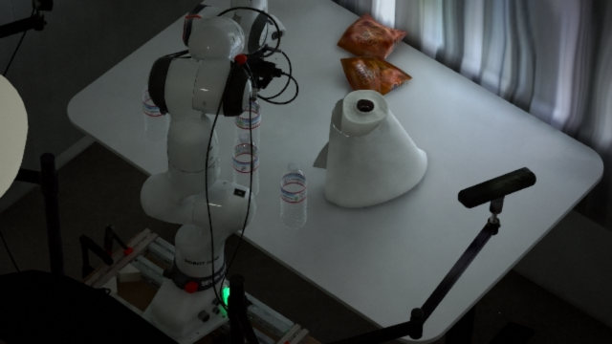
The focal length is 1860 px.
What's the camera depth reading for point (x=555, y=331)?
A: 5.24 m
B: 1.50 m
C: 2.80 m
Answer:
A
what depth is the water bottle seen at (x=294, y=211) at
A: 2.42 m
B: 4.45 m
Answer:
B
What is the depth value of the white paper towel roll seen at (x=377, y=165)?
A: 4.43 m
B: 7.28 m
Answer:
A
Please tell me the depth of point (x=383, y=72) as seen from the camera.
A: 3.24 m
B: 2.17 m
C: 4.83 m
D: 1.46 m
Answer:
C
Please compute the straight-line distance between point (x=560, y=298) and the water bottle seen at (x=294, y=211).
A: 2.08 m
B: 3.63 m
C: 6.35 m
D: 1.19 m
Answer:
D
Tell me how far it is between the white paper towel roll seen at (x=377, y=165) and point (x=555, y=331).
A: 0.64 m
B: 1.07 m
Answer:
B
